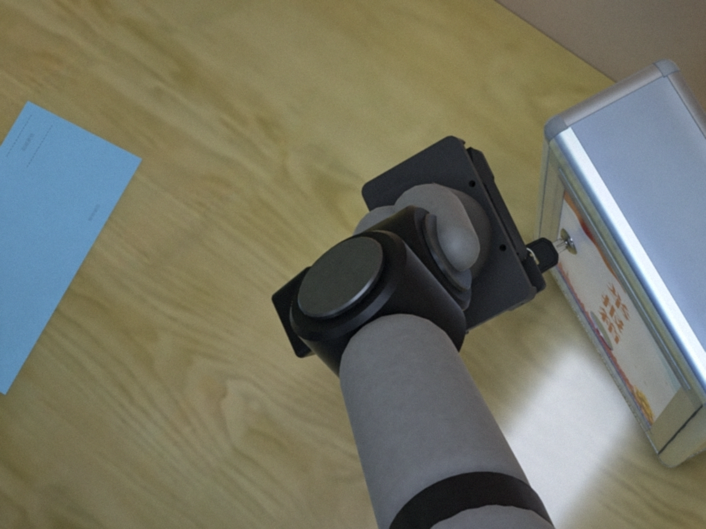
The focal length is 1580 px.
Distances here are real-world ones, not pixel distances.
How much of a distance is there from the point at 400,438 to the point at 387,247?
0.121 metres

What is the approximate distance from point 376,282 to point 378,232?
3.5 cm

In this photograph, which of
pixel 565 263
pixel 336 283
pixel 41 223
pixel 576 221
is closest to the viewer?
pixel 336 283

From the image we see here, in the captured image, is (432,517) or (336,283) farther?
(336,283)

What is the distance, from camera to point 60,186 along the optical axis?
1204mm

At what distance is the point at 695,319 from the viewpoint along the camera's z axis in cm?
86.4

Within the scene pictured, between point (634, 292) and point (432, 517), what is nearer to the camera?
point (432, 517)

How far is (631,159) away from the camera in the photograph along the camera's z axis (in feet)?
2.911

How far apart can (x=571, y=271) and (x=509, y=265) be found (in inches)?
8.92

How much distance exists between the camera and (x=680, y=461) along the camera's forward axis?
1080mm

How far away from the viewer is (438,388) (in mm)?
631

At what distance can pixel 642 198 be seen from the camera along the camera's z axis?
88.2cm

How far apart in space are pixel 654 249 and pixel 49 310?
1.650 ft

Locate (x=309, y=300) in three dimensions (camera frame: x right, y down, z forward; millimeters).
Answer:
(-20, 16, 708)

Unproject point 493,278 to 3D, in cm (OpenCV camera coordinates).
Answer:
(7.7, 0.8, 86.4)

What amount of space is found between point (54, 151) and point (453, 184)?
0.442 metres

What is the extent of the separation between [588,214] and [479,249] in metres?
0.153

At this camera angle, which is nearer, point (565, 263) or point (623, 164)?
point (623, 164)

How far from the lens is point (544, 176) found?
972 mm

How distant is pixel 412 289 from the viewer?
27.37 inches

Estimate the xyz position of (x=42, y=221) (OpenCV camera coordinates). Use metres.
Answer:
(-0.236, -0.032, 1.199)

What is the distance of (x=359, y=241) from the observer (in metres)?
0.716

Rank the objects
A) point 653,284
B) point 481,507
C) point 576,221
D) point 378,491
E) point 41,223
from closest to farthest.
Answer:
point 481,507, point 378,491, point 653,284, point 576,221, point 41,223
